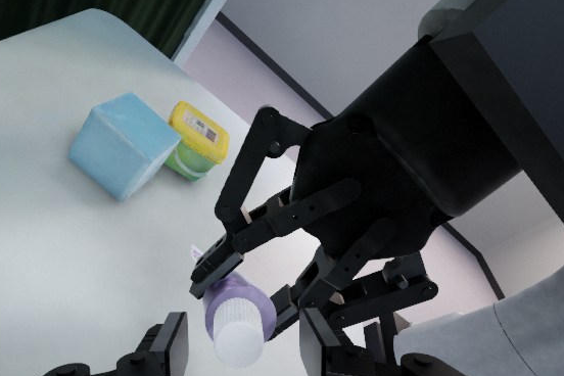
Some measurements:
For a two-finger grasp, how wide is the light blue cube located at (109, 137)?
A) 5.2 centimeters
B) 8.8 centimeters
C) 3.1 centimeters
B) 8.8 centimeters
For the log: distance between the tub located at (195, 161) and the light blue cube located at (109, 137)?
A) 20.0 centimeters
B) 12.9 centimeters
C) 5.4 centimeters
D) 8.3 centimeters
B) 12.9 centimeters
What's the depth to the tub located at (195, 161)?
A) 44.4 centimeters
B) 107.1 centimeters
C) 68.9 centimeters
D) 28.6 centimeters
A) 44.4 centimeters
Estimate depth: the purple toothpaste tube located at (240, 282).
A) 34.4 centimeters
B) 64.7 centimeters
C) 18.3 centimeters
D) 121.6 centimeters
C) 18.3 centimeters
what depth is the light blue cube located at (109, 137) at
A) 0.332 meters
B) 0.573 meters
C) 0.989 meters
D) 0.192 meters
A) 0.332 meters
